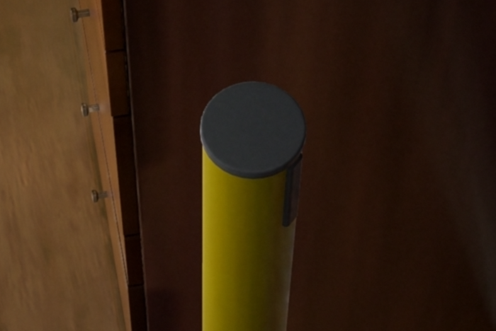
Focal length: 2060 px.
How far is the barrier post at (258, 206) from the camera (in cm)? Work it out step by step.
Physical size ≈ 6.6 cm
Edge pixels: (202, 206), (298, 206)
Size in the image = 298 - 202 = 96 px
Depth = focal length × physical size / size in the image = 2060 × 6.6 / 96 = 141.6 cm
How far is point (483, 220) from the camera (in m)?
2.002
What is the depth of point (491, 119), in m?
1.821
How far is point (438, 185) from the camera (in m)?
1.918
